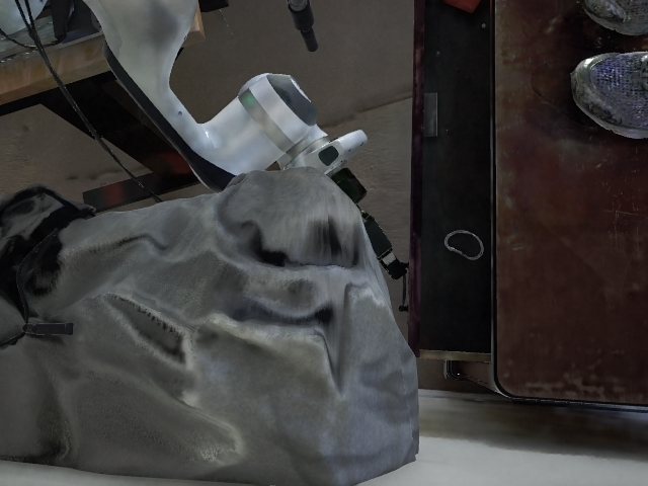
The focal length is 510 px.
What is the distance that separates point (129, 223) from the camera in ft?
1.437

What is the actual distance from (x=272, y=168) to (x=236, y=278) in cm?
122.1

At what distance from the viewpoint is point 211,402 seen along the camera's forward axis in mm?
371

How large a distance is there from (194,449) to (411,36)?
1497mm

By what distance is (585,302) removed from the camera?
0.629 meters

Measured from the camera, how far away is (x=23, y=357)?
0.438 metres

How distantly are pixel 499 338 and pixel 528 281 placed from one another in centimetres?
8.0

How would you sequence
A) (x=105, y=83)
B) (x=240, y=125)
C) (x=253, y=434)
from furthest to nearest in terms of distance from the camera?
(x=105, y=83)
(x=240, y=125)
(x=253, y=434)

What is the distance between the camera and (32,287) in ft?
1.438

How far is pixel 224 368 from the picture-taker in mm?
378

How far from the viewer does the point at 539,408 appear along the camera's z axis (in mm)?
1168

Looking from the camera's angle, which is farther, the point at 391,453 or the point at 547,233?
the point at 547,233

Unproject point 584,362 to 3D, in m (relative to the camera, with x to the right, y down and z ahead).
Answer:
(0.313, 0.144, 0.615)

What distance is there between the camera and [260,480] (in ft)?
1.304

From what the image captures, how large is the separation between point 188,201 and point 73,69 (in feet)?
1.981

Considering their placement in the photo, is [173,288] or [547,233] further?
[547,233]

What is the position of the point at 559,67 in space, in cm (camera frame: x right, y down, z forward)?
(32.1, -23.9, 69.7)
